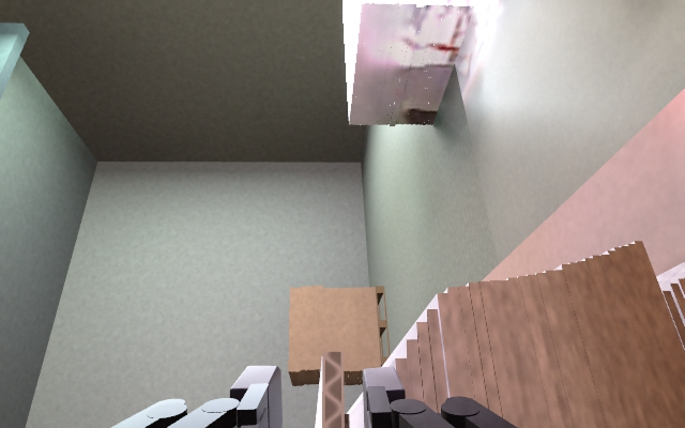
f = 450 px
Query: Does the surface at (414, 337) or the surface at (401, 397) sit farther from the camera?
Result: surface at (414, 337)
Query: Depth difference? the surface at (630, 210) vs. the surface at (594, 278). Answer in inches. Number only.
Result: 4.1
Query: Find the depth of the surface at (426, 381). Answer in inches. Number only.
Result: 6.5
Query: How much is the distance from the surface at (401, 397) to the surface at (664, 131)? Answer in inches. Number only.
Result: 10.9
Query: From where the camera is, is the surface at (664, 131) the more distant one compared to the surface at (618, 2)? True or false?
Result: False.
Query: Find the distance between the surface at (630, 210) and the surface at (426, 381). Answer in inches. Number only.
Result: 9.1
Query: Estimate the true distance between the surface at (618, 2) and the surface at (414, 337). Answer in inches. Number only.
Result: 66.6
